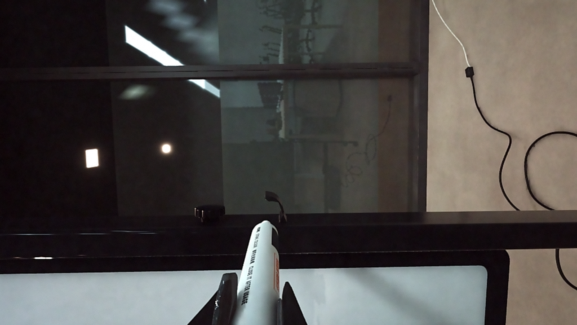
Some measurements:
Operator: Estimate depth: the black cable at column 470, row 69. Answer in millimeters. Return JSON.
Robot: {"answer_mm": 1388}
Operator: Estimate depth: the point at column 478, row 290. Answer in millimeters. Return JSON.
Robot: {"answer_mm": 259}
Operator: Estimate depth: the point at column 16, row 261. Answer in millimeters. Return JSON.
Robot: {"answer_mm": 240}
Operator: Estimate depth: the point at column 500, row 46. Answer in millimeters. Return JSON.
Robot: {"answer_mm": 1215}
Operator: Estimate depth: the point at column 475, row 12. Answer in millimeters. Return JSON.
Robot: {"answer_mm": 1365}
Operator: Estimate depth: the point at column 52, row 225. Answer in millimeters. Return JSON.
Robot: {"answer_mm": 239}
